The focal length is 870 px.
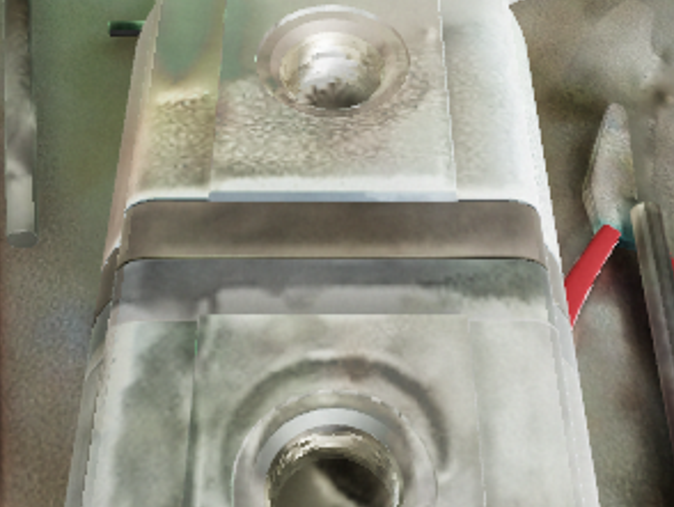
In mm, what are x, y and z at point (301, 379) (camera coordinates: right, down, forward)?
(-6, 20, 136)

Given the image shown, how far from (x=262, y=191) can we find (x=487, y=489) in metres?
0.065

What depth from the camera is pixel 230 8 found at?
0.182m

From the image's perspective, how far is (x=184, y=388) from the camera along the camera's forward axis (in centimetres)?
13.8

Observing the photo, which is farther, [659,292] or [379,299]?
[659,292]

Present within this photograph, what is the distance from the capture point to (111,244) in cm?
17.5

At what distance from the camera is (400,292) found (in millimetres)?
147

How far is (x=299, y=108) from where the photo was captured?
169 mm

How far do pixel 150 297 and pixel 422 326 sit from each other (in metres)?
0.046

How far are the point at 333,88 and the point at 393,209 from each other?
48 mm

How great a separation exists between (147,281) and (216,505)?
42 millimetres

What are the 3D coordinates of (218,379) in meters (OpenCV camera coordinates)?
(-0.019, 0.020, 0.136)

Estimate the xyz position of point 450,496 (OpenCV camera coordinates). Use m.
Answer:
(0.017, 0.036, 0.126)

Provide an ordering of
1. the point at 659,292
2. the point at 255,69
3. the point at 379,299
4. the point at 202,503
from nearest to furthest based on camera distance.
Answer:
the point at 202,503 < the point at 379,299 < the point at 255,69 < the point at 659,292

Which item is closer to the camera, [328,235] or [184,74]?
[328,235]

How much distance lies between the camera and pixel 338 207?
0.515 feet

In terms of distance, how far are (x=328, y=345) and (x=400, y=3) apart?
81mm

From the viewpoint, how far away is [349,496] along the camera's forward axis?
0.477ft

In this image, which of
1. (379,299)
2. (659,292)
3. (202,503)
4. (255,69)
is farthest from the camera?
(659,292)

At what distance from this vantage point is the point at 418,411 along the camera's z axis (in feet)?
0.439

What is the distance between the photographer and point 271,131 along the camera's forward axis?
6.45 inches

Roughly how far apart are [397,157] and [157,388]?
60mm

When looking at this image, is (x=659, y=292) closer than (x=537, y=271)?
No
